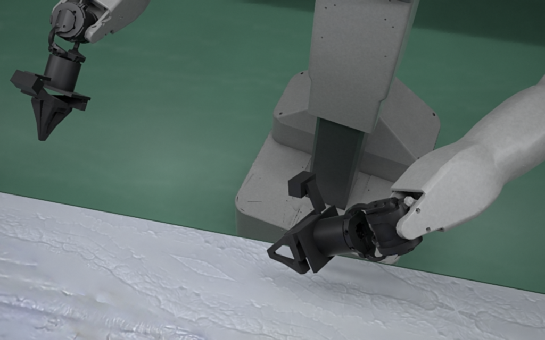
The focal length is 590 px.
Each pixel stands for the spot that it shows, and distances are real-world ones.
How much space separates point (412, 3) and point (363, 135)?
42.8cm

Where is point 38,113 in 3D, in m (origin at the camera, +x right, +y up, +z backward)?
(-0.415, 0.100, -1.052)

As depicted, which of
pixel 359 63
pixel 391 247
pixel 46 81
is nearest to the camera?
pixel 391 247

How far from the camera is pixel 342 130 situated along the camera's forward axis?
145.2 centimetres

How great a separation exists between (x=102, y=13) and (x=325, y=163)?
0.710 meters

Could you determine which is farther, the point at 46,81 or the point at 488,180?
the point at 46,81

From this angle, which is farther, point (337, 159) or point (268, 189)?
point (268, 189)

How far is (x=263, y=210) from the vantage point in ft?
5.626

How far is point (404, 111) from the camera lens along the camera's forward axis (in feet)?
5.616

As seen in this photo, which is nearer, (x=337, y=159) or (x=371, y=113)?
(x=371, y=113)

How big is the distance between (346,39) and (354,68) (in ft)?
0.252

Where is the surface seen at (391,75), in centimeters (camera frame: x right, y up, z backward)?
(24.9, 19.7, -123.5)

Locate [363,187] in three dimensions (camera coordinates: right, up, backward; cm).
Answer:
(27.1, -5.3, -177.1)

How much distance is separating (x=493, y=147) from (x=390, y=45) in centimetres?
41.6

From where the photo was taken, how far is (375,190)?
1762mm

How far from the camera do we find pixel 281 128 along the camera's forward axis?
5.876ft

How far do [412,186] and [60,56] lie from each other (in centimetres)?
64.9

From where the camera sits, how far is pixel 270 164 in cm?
180.8

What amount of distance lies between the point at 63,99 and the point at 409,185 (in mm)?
649

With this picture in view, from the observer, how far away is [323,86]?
1332 millimetres

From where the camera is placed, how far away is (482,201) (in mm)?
809

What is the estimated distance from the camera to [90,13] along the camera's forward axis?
1.073 m

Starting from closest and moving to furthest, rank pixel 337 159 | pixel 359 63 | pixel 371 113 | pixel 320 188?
pixel 359 63 < pixel 371 113 < pixel 337 159 < pixel 320 188
